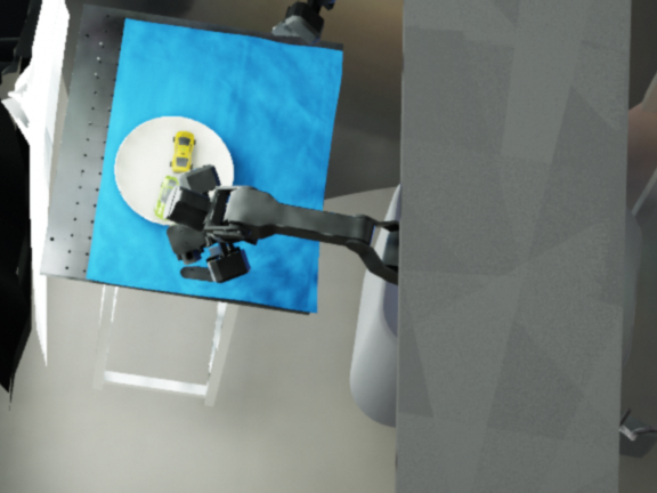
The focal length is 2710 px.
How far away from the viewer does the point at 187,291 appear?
4.453 meters

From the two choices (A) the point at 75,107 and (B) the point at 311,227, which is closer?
(B) the point at 311,227

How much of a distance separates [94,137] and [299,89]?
362mm

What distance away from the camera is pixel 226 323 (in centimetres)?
474.7

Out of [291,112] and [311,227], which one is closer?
[311,227]

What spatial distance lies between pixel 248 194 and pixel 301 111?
0.448 m

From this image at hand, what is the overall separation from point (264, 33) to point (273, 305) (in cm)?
49.7

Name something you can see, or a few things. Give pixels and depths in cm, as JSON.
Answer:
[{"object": "yellow toy car", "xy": [180, 142], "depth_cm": 452.6}]

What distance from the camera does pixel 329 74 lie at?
462.8 centimetres

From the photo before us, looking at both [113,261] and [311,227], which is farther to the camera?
[113,261]

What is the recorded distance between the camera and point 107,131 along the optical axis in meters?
4.544

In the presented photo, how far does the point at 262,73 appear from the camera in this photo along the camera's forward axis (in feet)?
15.139

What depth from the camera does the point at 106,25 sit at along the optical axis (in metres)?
4.616

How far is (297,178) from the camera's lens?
4.551 meters

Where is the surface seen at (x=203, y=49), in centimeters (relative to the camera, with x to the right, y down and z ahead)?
(-21.3, -33.6, 461.8)

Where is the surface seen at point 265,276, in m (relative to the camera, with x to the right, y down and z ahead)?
(-0.105, 0.050, 4.479)

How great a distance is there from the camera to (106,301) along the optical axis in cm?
471.6

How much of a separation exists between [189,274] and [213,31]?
0.448 metres
